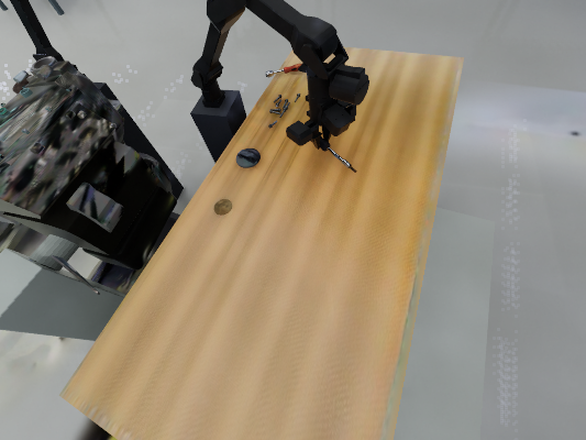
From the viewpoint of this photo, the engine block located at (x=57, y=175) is 647mm away.
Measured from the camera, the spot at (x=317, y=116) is 618mm away.
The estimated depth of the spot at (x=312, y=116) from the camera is 626mm.
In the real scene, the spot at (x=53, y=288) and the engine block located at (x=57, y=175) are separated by 367mm, point to point.
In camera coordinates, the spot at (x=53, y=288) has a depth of 757mm.
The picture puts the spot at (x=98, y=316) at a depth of 939mm.
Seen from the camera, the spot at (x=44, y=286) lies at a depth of 731mm.
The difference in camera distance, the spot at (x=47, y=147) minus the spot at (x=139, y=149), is -649mm.
